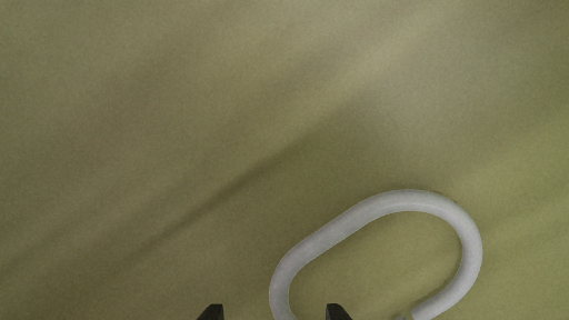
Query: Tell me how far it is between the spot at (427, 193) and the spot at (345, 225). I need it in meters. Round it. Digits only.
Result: 0.02
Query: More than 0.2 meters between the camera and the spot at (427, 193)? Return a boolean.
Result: false
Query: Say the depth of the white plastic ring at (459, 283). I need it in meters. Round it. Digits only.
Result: 0.12
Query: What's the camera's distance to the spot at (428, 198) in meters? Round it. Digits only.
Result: 0.11
